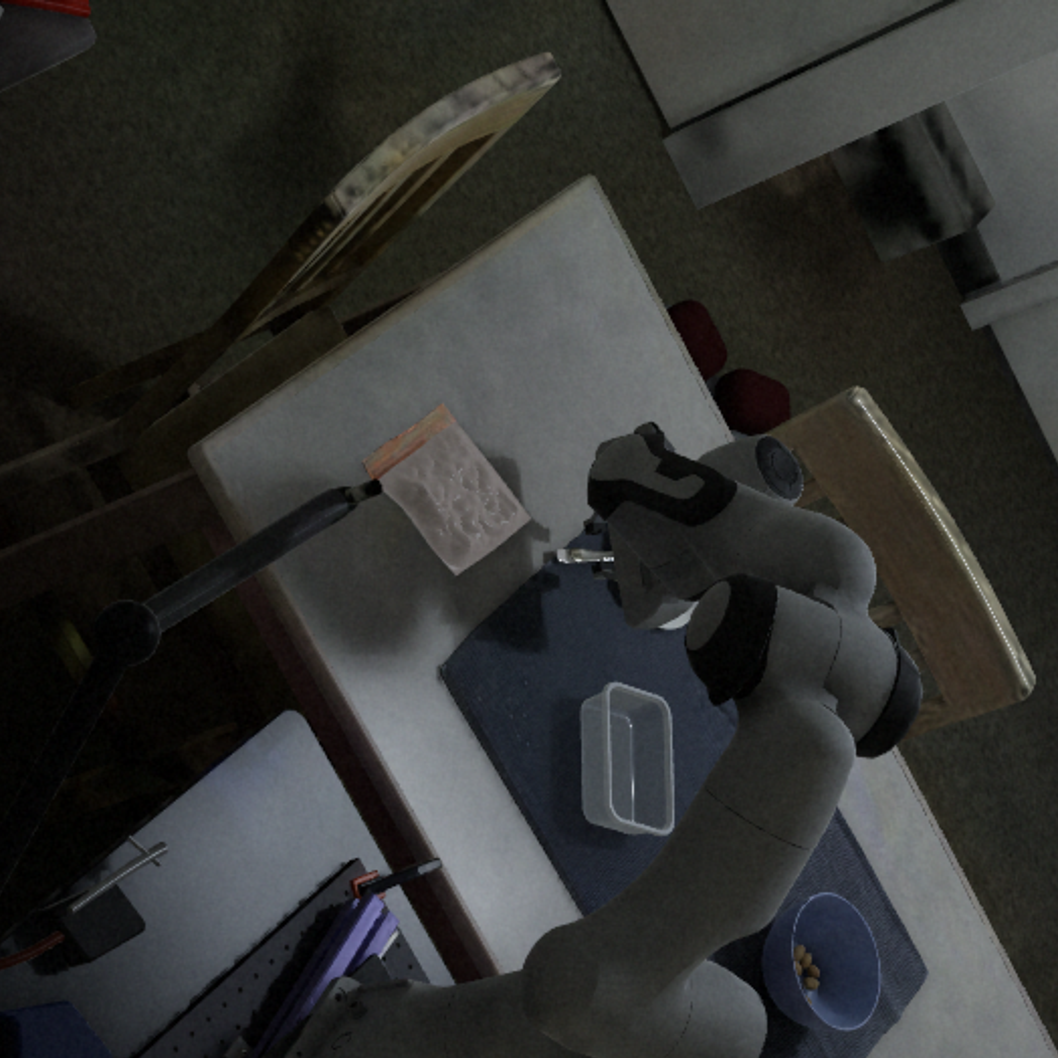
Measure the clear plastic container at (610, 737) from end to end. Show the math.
True size ~ 15.4 cm
Edge pixels: (627, 686), (627, 833)
Size in pixels = 833 - 686 = 147 px
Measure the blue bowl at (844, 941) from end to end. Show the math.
True size ~ 15.2 cm
Edge pixels: (820, 892), (820, 1029)
Size in pixels = 1029 - 892 = 137 px
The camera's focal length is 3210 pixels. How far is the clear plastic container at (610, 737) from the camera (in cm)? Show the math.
Depth = focal length * true size / size in pixels = 3210 * 15.4 / 147 = 336.3 cm
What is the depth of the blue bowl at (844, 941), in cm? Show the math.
Depth = focal length * true size / size in pixels = 3210 * 15.2 / 137 = 356.1 cm
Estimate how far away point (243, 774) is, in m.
3.04
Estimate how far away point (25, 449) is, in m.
3.92
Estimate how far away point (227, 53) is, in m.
4.34
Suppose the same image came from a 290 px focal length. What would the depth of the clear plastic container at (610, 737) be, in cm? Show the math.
Depth = focal length * true size / size in pixels = 290 * 15.4 / 147 = 30.4 cm
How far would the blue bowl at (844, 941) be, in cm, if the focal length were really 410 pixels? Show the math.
Depth = focal length * true size / size in pixels = 410 * 15.2 / 137 = 45.5 cm
